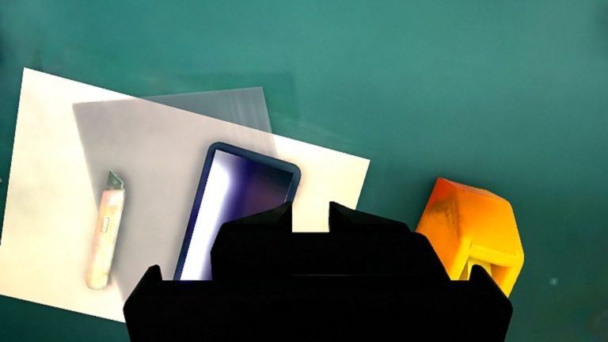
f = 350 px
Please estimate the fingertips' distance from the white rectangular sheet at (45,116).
255 millimeters
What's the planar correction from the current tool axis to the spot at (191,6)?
left 96 millimeters, up 110 millimeters
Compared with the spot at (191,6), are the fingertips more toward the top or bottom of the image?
bottom
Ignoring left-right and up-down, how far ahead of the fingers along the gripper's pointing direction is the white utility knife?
91 millimeters
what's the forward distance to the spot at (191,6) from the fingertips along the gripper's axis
145 millimeters
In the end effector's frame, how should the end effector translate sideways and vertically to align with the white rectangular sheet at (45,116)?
left 223 millimeters, up 24 millimeters
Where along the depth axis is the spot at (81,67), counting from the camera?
295 millimeters
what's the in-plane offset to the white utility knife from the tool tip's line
left 170 millimeters, down 57 millimeters
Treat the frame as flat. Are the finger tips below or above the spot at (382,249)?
above
